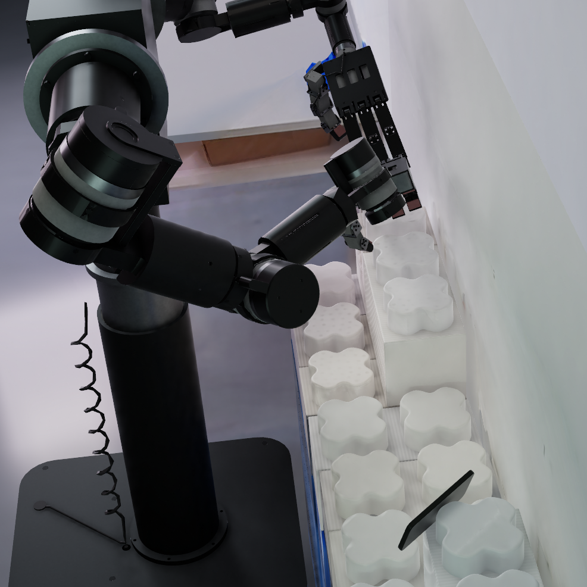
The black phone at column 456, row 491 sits 2.08 m from the camera.
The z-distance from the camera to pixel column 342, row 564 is 2.25 m.
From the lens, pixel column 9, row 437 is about 3.76 m away.
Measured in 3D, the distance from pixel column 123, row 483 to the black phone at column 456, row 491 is 1.10 m.
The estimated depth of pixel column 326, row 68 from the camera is 2.85 m.
